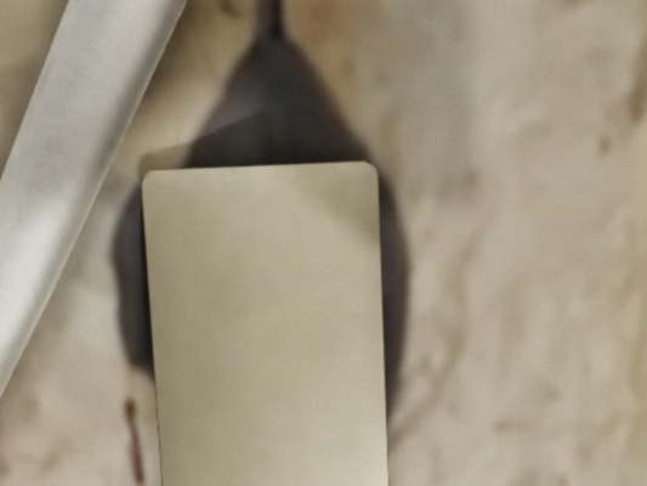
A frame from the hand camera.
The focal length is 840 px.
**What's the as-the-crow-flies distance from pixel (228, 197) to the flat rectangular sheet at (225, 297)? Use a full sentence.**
Pixel (228, 197) and the flat rectangular sheet at (225, 297) are 1.7 centimetres apart.

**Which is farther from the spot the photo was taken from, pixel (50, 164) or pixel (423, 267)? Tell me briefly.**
For pixel (50, 164) versus pixel (423, 267), the deeper object is pixel (423, 267).

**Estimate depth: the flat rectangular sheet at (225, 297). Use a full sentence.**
The flat rectangular sheet at (225, 297) is at a depth of 14.4 centimetres.

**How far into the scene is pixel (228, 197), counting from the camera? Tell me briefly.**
Measured from the camera, pixel (228, 197) is 14.2 centimetres away.

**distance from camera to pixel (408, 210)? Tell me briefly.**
The image puts pixel (408, 210) at a depth of 14.9 centimetres.

